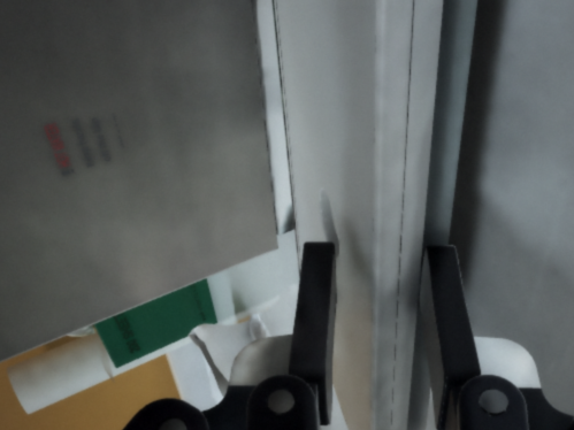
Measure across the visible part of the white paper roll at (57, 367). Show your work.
Real size ≈ 5.7 cm
Opposite edges: (50, 349), (70, 395)
Apparent size = √((70 − 50)² + (395 − 349)²) = 50 px
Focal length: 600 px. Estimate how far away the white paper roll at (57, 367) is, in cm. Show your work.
Distance = focal length × real size ÷ apparent size = 600 × 5.7 ÷ 50 = 68.4 cm
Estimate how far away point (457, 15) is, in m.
0.111
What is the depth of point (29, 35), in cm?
17.8
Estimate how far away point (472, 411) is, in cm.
10.4
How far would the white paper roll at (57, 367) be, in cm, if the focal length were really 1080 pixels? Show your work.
Distance = focal length × real size ÷ apparent size = 1080 × 5.7 ÷ 50 = 123.1 cm
